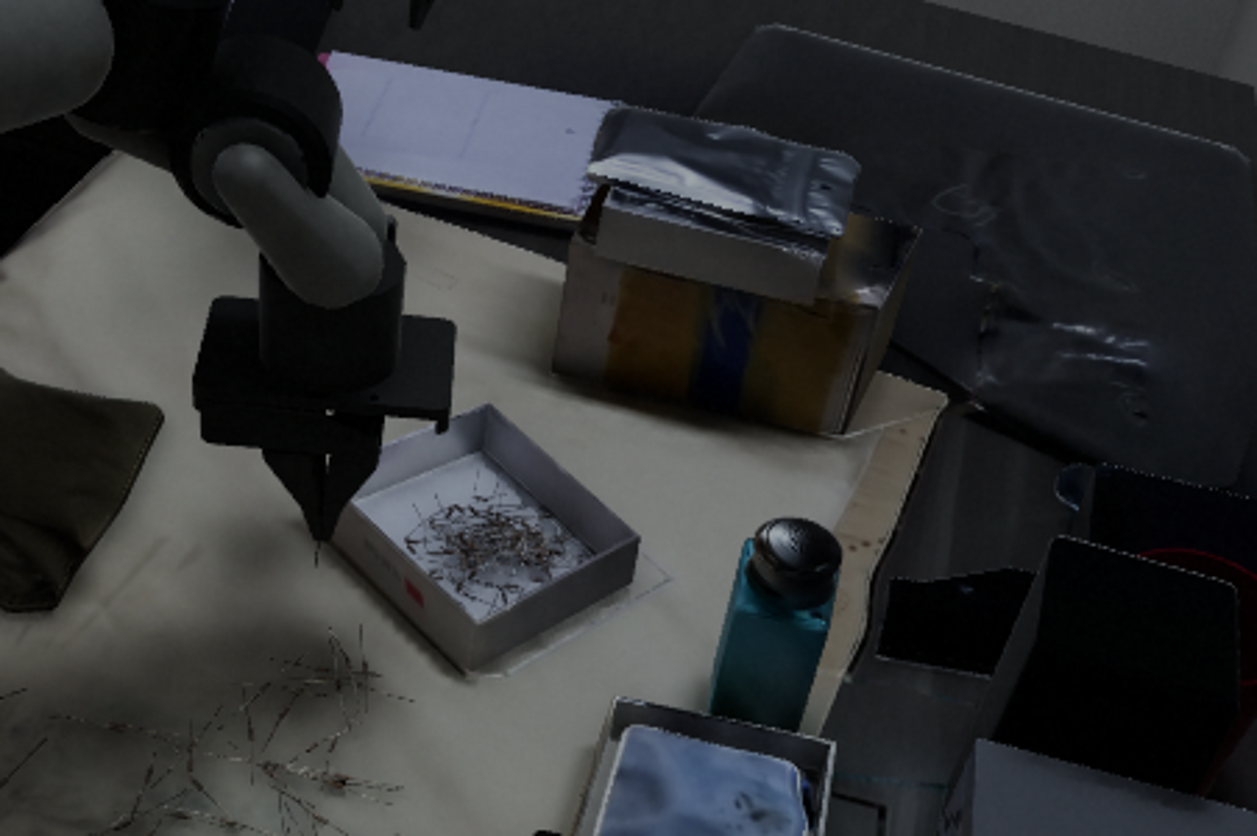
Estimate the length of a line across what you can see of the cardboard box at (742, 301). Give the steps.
Physical span ~ 19.7 cm
Opposite edges: (566, 264), (891, 334)
Apparent span = sqrt((891 - 566)**2 + (334 - 264)**2) = 332 px
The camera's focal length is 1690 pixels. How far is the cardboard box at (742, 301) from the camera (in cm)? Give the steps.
Depth = focal length * physical span / apparent span = 1690 * 19.7 / 332 = 100.3 cm
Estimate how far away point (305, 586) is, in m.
0.82
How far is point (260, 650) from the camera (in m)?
0.79
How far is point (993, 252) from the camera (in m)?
1.14
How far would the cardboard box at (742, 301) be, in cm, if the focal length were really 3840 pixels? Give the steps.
Depth = focal length * physical span / apparent span = 3840 * 19.7 / 332 = 227.9 cm
